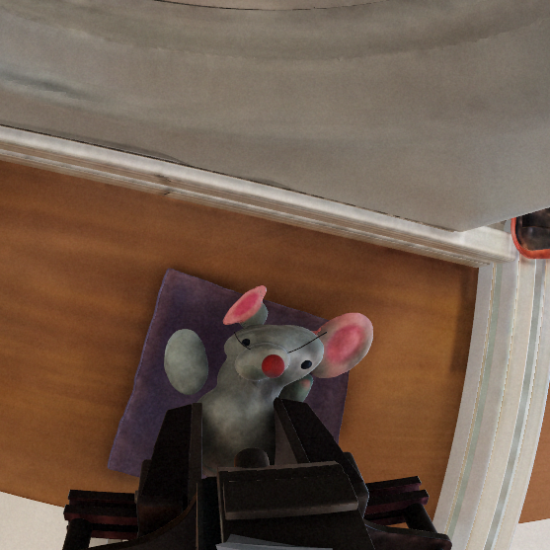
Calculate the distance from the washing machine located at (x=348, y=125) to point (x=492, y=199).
about 77 mm
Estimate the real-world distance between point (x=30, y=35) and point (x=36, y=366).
about 156 mm
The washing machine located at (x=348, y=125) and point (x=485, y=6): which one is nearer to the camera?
point (x=485, y=6)
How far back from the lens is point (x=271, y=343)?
about 151 mm
